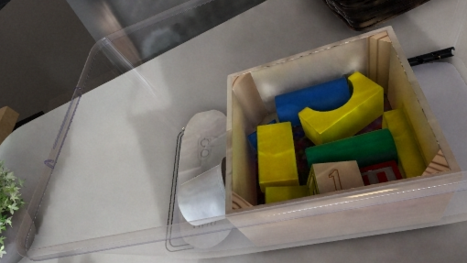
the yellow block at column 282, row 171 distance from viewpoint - 22 centimeters
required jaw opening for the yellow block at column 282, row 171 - 3 centimeters
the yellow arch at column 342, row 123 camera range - 23 centimeters
